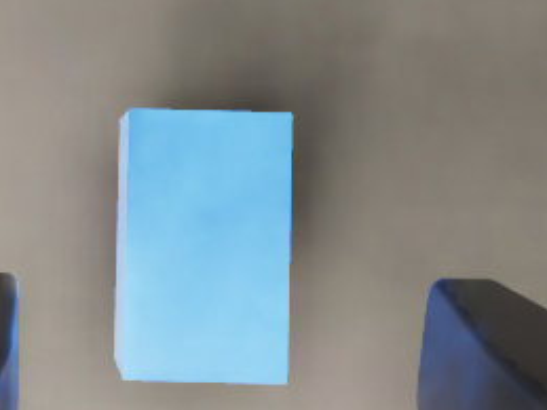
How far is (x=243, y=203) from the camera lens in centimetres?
12.3

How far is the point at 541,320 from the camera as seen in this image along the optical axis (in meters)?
0.101

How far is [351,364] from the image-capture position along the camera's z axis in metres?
0.151

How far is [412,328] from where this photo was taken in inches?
5.97

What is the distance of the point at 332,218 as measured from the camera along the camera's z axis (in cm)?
15.1

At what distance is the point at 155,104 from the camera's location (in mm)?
148

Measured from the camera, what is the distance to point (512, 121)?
153 millimetres

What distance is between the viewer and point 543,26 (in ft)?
0.503

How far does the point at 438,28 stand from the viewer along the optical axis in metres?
0.152
